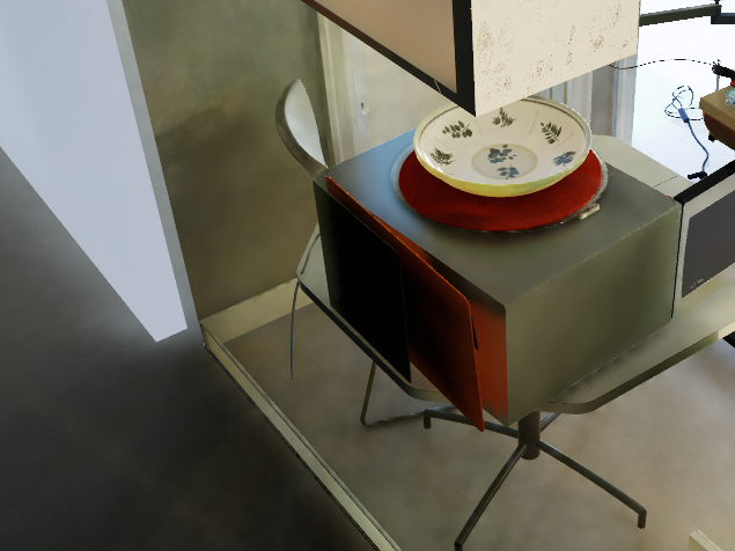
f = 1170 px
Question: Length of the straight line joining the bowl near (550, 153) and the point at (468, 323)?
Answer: about 0.46 meters

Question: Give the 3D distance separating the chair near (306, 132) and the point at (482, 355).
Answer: about 1.18 meters

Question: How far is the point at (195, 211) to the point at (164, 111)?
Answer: about 0.32 meters

